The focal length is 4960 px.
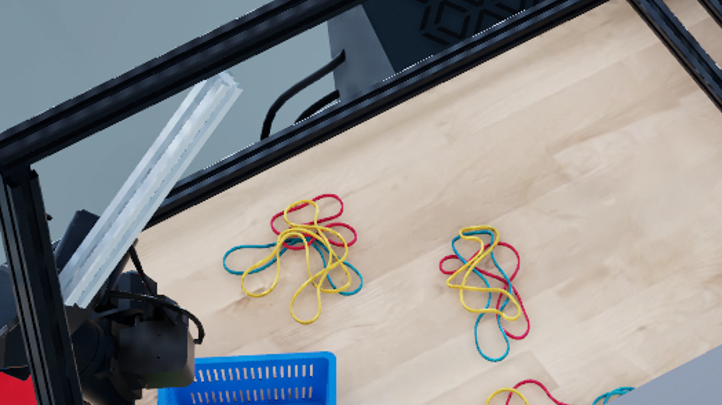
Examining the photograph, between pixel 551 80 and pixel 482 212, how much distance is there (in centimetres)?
16.5

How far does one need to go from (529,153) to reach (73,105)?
1.397 metres

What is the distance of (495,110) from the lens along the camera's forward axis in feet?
14.832

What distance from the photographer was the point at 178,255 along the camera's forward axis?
4443mm

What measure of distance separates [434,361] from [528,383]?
0.284 ft

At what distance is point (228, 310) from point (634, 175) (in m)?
0.388

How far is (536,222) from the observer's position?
4.436m

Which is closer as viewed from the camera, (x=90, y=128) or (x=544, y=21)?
(x=90, y=128)

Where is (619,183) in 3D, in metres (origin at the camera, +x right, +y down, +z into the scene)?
(0.232, -0.017, 4.456)

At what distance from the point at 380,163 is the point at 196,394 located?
0.312 m

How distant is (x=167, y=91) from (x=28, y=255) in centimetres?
13.9

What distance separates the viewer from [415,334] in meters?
4.368

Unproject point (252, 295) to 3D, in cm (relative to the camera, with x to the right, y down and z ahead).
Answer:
(-9.6, 8.3, 440.4)

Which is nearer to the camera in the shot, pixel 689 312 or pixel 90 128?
pixel 90 128

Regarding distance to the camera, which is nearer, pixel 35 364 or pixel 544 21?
pixel 35 364

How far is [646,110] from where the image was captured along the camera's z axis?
4507 mm

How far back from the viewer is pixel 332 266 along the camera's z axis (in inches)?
173.48

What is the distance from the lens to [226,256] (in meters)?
4.436

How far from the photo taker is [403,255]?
4424mm

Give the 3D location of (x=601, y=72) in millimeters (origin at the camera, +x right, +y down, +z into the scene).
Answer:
(220, -119, 4540)

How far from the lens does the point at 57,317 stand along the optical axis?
3.229m
